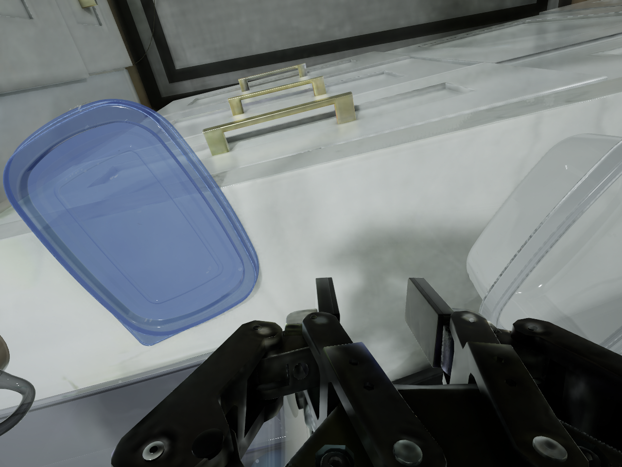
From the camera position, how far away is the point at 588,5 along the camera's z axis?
0.845m

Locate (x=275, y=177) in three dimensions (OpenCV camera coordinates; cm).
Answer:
(-2.3, -3.6, 24.0)

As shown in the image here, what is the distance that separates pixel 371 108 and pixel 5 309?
1.197ft

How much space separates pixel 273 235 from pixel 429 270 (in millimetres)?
122

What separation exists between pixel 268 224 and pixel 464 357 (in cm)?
17.1

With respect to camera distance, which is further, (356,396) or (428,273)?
(428,273)

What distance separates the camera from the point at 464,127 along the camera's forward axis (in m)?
0.241

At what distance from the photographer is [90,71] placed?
0.691 meters

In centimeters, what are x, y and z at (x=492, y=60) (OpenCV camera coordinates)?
(23.4, -22.3, 47.9)

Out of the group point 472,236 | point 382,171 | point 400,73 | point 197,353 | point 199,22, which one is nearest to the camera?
point 382,171

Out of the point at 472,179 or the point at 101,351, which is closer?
the point at 472,179

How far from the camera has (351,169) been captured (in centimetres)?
24.2

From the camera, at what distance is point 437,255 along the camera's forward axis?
27.9 centimetres

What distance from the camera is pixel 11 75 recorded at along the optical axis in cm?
48.0

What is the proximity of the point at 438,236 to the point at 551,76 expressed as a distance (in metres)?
0.192

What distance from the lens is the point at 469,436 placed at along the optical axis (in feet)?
0.258

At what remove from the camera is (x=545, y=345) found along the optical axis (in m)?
0.112
